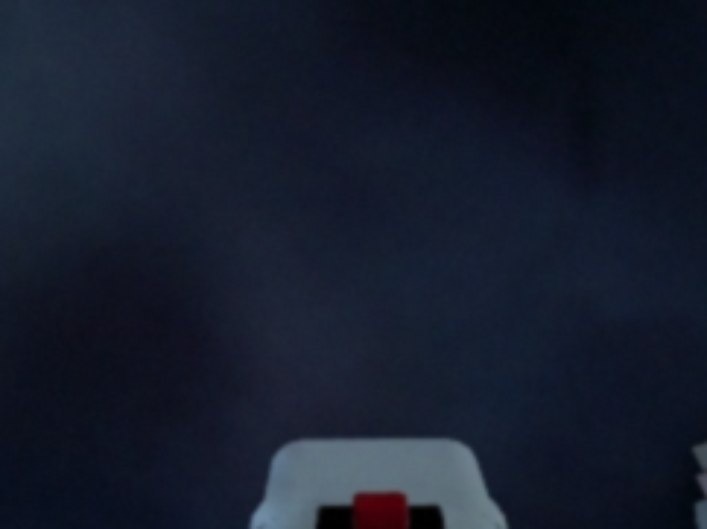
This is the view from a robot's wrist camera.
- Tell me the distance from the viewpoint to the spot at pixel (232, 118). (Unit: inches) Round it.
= 11
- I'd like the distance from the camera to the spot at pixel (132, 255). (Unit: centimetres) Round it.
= 29
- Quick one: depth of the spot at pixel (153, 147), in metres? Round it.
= 0.28
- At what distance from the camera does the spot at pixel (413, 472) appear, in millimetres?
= 202
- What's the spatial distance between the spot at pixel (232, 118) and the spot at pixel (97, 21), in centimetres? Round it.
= 4
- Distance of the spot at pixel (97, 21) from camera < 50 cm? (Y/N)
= Y
